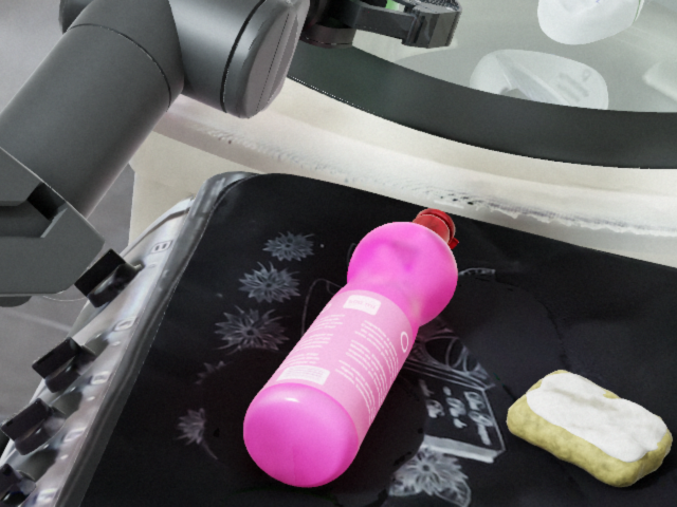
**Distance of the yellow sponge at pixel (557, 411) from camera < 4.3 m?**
yes

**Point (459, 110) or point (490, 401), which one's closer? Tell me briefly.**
Point (490, 401) is closest.

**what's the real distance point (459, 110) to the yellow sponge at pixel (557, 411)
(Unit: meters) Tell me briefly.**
It comes to 0.45 m.

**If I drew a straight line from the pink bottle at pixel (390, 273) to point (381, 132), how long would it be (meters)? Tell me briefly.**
Around 0.36 m.

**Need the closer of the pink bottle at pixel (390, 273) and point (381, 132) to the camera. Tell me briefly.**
It's the pink bottle at pixel (390, 273).

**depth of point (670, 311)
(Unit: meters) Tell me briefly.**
It's about 1.91 m away.

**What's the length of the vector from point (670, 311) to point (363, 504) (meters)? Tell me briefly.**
About 0.32 m.

